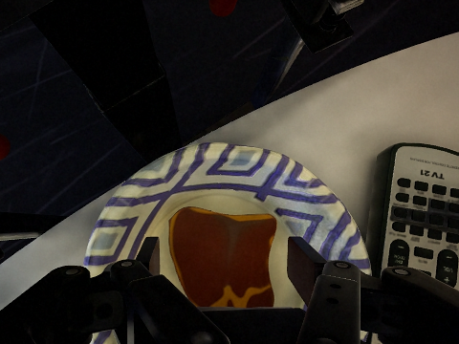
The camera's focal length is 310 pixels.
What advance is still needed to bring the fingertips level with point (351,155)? 4.6 cm
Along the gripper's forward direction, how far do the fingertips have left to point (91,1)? 4.3 cm
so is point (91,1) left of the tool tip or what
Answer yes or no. yes
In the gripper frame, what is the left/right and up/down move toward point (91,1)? 7.9 cm left, 14.5 cm up
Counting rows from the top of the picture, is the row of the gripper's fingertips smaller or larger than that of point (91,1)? larger
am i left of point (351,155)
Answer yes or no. yes
